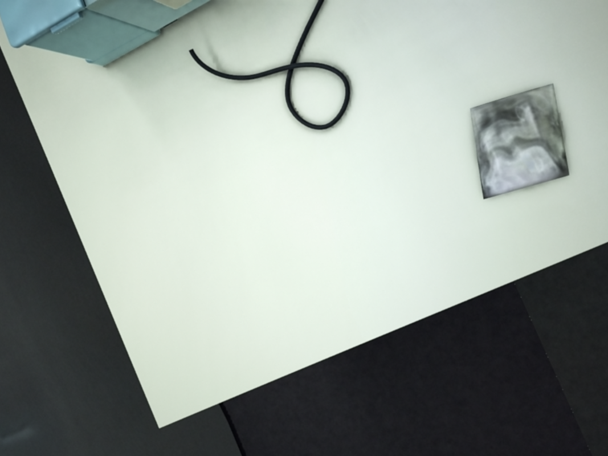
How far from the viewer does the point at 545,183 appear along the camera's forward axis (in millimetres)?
1004

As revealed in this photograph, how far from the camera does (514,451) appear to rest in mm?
1807

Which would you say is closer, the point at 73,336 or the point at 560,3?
the point at 560,3

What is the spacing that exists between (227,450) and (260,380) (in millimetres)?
904

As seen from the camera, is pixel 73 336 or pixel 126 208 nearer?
pixel 126 208

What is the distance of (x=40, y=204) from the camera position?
1903mm

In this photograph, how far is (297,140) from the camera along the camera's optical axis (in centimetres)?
113.0

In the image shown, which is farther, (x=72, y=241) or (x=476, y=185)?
(x=72, y=241)

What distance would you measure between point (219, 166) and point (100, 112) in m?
0.240

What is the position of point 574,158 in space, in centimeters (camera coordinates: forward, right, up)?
(98.8, 36.3, 9.4)

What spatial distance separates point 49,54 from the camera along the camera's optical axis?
1283mm

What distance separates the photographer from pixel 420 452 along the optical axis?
1893mm

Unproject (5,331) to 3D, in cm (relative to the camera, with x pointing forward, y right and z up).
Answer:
(159.9, -63.5, -22.0)

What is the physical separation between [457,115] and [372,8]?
0.660 ft

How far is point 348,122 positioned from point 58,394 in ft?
3.085

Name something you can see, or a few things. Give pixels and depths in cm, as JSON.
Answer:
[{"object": "small grey square", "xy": [506, 141], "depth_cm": 100.5}]

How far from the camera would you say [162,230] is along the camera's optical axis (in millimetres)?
1224

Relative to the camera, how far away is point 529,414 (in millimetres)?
1789
